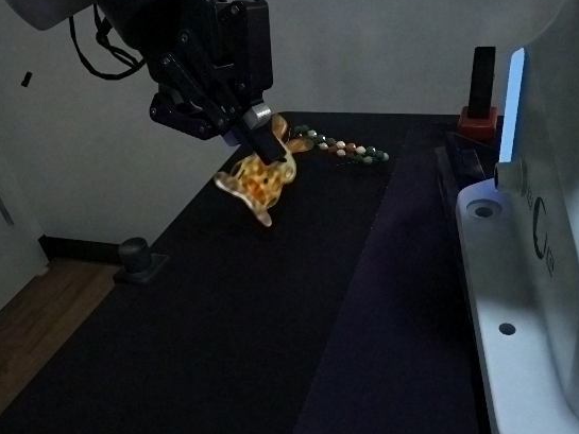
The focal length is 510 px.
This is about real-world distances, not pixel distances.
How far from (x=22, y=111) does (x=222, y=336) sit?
146.9 centimetres

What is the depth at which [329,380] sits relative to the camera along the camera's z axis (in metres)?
0.230

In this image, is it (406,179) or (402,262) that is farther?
(406,179)

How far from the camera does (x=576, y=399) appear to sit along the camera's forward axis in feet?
0.519

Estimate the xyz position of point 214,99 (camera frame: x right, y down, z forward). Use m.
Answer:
(-0.053, -0.083, 0.358)

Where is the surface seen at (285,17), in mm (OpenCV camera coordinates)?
(-9, -426, 1087)

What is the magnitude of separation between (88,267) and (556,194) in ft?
5.895

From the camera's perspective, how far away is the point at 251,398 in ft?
0.797

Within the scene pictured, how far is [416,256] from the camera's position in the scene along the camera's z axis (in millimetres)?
289

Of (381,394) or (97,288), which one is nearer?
(381,394)

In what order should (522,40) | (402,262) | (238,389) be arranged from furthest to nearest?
(522,40), (402,262), (238,389)

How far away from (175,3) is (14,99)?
1350 millimetres

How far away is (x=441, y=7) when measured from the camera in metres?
0.983

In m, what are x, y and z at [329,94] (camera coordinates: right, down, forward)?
(0.092, -0.277, 1.161)

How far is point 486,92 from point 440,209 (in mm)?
130

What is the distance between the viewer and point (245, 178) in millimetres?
338

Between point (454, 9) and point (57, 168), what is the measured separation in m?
1.223

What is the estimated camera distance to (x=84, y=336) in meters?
0.292

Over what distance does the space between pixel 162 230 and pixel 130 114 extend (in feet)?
1.306

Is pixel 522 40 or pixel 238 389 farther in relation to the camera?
pixel 522 40

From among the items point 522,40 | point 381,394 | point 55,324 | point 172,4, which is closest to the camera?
point 381,394

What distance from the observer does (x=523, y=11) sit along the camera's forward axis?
3.099ft

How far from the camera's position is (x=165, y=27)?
0.355 meters
